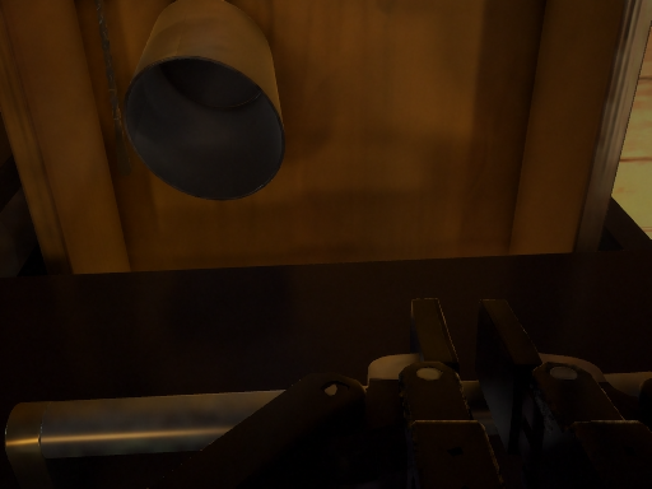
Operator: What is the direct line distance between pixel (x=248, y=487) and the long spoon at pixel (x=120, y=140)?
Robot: 30.1 cm
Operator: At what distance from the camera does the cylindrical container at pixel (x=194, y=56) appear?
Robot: 26.2 cm
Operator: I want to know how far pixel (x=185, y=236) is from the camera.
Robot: 40.0 cm
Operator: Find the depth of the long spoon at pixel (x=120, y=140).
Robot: 36.3 cm
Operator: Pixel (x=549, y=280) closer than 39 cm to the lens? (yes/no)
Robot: Yes
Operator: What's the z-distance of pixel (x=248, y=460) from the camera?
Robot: 10.0 cm
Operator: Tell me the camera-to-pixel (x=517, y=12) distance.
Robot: 34.0 cm
